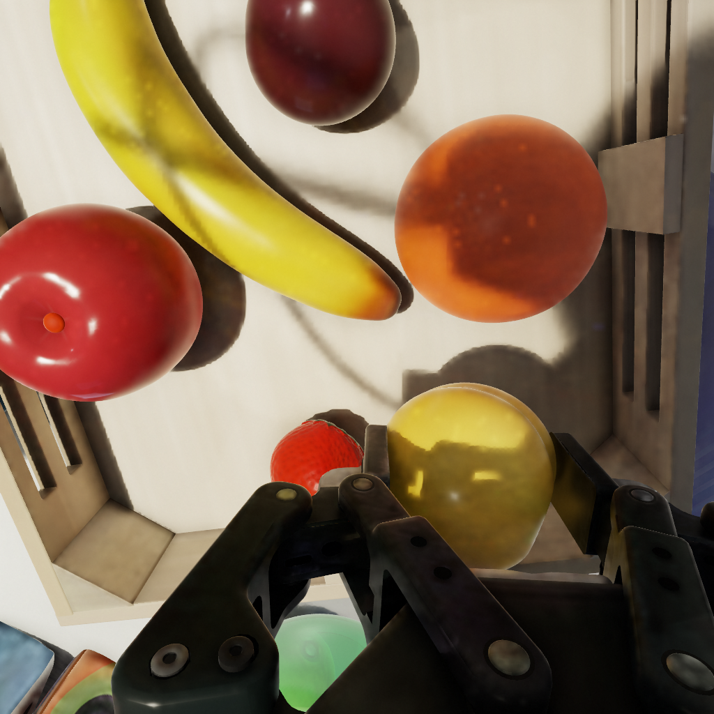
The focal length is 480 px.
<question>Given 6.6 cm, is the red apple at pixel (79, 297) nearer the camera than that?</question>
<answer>Nope.</answer>
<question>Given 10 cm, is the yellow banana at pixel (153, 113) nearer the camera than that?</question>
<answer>Nope.</answer>
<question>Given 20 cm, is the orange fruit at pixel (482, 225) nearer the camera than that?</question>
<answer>Yep.</answer>
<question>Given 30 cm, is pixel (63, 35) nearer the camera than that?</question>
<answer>Yep.</answer>
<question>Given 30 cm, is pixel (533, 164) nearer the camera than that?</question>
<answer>Yep.</answer>
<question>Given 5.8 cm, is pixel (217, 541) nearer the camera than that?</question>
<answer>Nope.</answer>
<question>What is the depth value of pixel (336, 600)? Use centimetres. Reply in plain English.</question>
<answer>27.8 cm from the camera.</answer>
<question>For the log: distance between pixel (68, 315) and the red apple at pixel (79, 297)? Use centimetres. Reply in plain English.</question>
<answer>0.9 cm or so.</answer>
